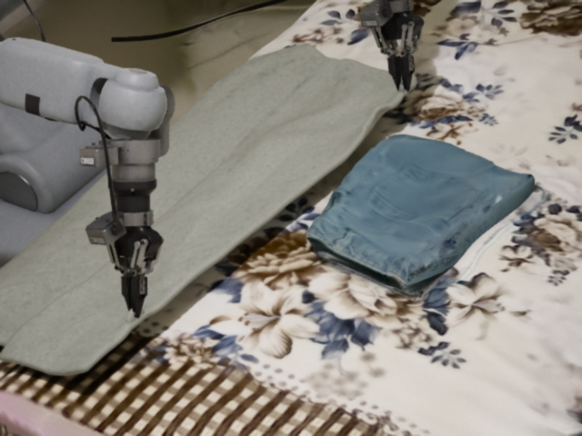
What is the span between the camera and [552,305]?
100.86 inches

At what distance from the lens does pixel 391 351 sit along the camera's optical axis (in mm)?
2492

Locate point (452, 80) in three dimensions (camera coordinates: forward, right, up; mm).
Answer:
(3068, 286, 244)

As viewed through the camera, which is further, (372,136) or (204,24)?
(204,24)

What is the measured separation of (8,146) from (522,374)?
121.8 cm

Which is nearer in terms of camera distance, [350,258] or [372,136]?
[350,258]

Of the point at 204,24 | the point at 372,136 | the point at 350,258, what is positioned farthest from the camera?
the point at 204,24

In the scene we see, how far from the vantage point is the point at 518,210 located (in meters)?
2.760

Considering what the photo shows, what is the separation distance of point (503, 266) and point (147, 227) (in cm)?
56.1

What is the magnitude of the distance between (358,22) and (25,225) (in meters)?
0.737

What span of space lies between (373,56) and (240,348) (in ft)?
2.770

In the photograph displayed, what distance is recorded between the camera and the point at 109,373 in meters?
2.496

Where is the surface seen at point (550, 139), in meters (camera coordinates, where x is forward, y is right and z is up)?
(2.908, 0.435, 0.132)

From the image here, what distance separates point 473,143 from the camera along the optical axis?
290.8 centimetres

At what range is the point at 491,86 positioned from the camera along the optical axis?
3.054m

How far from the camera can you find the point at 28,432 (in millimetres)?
2467

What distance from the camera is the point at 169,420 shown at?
240.4 centimetres
